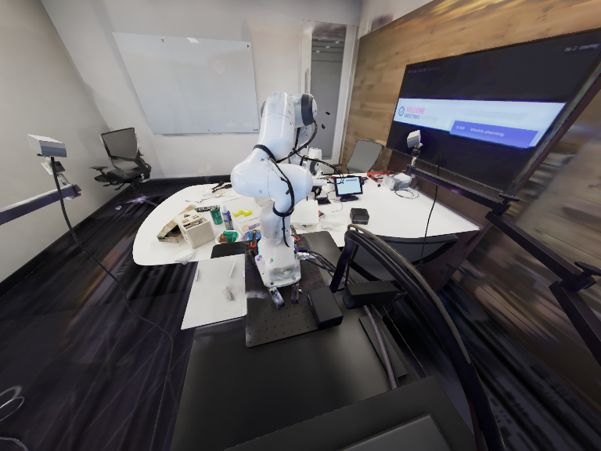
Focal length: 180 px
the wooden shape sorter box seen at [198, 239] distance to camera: 106 centimeters
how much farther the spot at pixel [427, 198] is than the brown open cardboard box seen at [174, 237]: 60 centimeters
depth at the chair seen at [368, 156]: 253 centimeters
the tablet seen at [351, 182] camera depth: 159 centimeters
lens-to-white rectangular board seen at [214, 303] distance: 63 centimeters
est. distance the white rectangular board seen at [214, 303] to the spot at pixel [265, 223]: 34 centimeters
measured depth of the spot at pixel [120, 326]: 142 centimeters
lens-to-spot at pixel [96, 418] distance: 102 centimeters
